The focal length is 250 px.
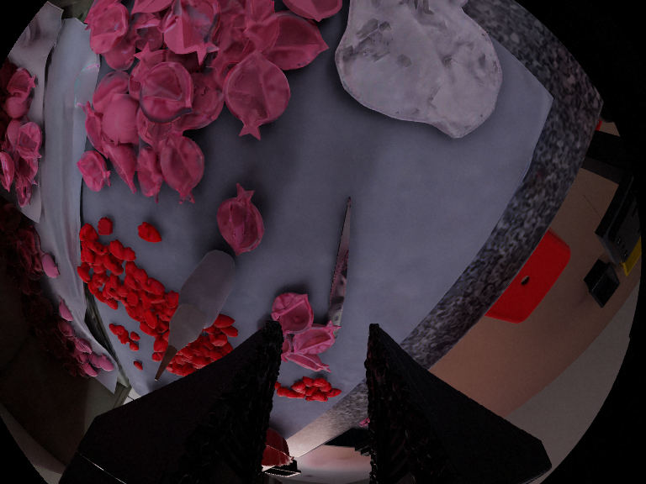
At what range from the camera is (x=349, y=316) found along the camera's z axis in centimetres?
18.3

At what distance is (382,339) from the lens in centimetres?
8.0

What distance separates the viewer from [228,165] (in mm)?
134

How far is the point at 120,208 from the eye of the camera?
150 mm

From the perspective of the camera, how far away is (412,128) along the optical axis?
11.9 centimetres

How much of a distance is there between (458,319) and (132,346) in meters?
0.354

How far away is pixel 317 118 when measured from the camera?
0.120m

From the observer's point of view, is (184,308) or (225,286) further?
(225,286)

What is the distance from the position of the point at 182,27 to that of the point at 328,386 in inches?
11.65

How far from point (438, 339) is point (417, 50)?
0.707 ft

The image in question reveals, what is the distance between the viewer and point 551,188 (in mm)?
126

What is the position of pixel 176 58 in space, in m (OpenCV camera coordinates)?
(-0.072, -0.090, 0.086)

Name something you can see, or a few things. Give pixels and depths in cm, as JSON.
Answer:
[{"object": "white sheet", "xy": [457, 87], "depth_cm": 10.1}, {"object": "metal tweezers", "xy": [336, 298], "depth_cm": 16.9}, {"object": "pink half-shell", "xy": [103, 122], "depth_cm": 9.8}, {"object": "white glue bottle", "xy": [220, 276], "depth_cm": 14.2}]

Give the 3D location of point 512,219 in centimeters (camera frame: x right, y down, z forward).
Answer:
(13.1, -1.5, 14.0)

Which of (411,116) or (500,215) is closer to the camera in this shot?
(411,116)

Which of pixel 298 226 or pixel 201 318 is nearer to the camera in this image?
pixel 201 318

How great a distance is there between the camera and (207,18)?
7.6 centimetres

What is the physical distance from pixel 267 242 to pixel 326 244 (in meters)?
0.037
